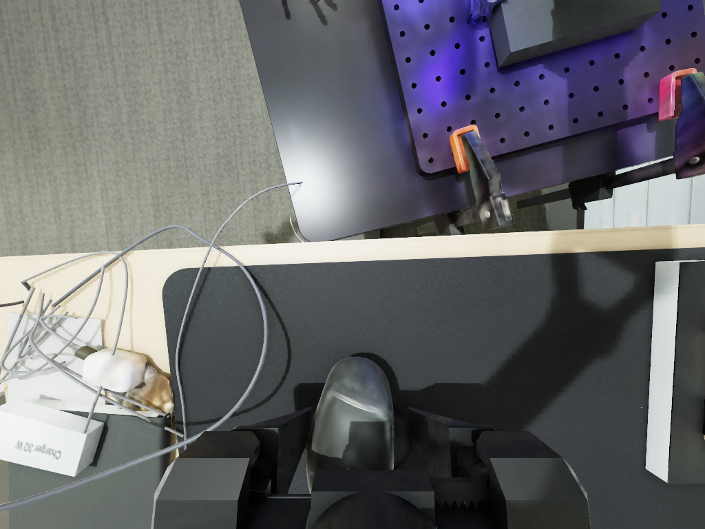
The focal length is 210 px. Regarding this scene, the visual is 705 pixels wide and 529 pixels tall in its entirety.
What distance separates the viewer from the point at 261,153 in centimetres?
93.2

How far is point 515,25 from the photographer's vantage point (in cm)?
19.3

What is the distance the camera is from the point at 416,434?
0.521 feet

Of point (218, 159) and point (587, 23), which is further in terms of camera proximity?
point (218, 159)

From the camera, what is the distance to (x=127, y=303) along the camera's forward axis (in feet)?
0.701

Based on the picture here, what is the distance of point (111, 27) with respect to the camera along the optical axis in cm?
89.8

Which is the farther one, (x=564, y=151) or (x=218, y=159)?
(x=218, y=159)

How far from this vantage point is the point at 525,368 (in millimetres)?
213

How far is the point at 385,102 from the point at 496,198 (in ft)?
0.506

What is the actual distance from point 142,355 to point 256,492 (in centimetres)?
20.6

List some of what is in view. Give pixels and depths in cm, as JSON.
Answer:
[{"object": "white charger box", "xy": [36, 425], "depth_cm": 19.0}, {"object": "long thin cable", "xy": [4, 506], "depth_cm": 11.3}]

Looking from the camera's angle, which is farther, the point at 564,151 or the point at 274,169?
the point at 274,169

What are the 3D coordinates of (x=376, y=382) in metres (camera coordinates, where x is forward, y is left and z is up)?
(0.159, -0.018, -0.089)

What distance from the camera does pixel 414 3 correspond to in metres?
0.210

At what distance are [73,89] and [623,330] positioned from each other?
1835 millimetres

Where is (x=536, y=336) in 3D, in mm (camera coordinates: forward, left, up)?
(211, -184, -72)

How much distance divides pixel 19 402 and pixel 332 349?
0.300m

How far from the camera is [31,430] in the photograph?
191 millimetres
